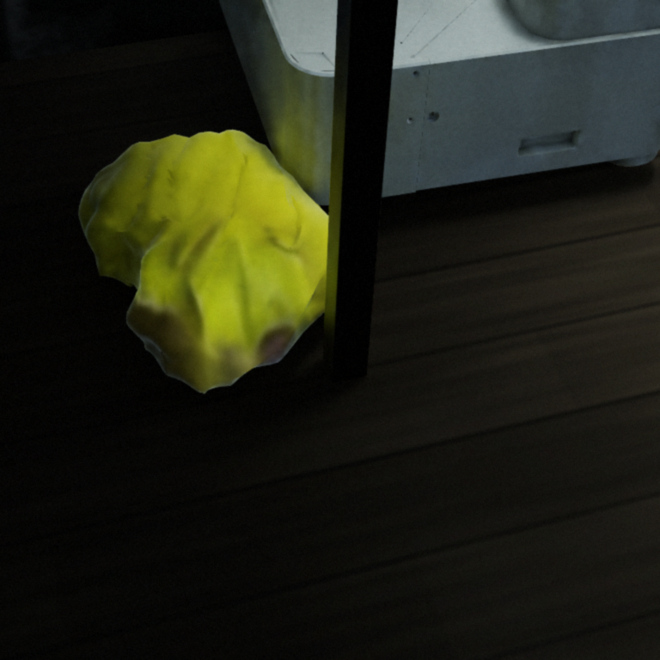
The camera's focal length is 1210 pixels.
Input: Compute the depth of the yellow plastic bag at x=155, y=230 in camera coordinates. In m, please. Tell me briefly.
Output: Looks like 1.30 meters.
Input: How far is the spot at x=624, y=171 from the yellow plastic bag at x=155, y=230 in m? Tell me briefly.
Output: roughly 0.64 meters
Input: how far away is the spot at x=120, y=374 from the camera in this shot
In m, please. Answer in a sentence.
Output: That's 1.33 meters.
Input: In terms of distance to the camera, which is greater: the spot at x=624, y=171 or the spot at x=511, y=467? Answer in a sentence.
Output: The spot at x=624, y=171 is more distant.
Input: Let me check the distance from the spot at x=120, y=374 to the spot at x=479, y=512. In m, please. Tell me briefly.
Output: Straight line: 0.42 meters.
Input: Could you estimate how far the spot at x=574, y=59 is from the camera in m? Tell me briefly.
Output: Somewhere near 1.37 meters.
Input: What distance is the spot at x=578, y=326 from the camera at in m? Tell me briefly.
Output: Roughly 1.40 meters from the viewpoint.
